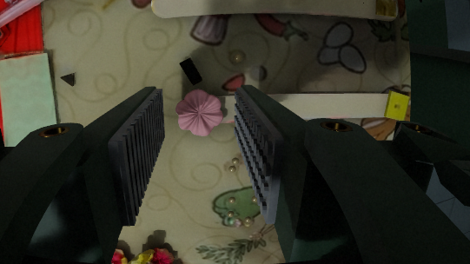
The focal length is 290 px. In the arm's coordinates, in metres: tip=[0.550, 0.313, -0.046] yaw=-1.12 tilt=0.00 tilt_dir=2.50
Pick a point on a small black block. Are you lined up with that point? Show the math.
Small black block: pixel (190, 65)
Going straight down, the gripper lands at: (199, 103)
Gap right in the picture ≈ -0.004 m
Gap up in the picture ≈ 0.019 m
Picture right, in the arm's axes = (cos(yaw), sin(yaw)) = (cos(-1.12), sin(-1.12)) = (0.436, -0.900)
Picture up, in the arm's axes = (-sin(yaw), cos(yaw)) = (0.900, 0.436)
Move = gap right · picture right + gap up · picture up = -0.004 · (0.436, -0.900) + 0.019 · (0.900, 0.436) = (0.015, 0.012) m
Goal = tip + move = (0.550, 0.313) + (0.015, 0.012) = (0.565, 0.325) m
Length of the move = √(0.015² + 0.012²) = 0.019 m
Lined up (within 0.02 m)? 0.019 < 0.02, so yes
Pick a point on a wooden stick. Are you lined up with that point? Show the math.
Wooden stick: pixel (191, 4)
Going straight down, the gripper lands at: (199, 103)
Gap right in the picture ≈ -0.003 m
Gap up in the picture ≈ 0.049 m
Picture right, in the arm's axes = (cos(yaw), sin(yaw)) = (cos(-1.12), sin(-1.12)) = (0.436, -0.900)
Picture up, in the arm's axes = (-sin(yaw), cos(yaw)) = (0.900, 0.436)
Move = gap right · picture right + gap up · picture up = -0.003 · (0.436, -0.900) + 0.049 · (0.900, 0.436) = (0.043, 0.024) m
Goal = tip + move = (0.550, 0.313) + (0.043, 0.024) = (0.593, 0.337) m
Length of the move = √(0.043² + 0.024²) = 0.049 m
Lined up (within 0.02 m)? 0.049 ≥ 0.02, so no
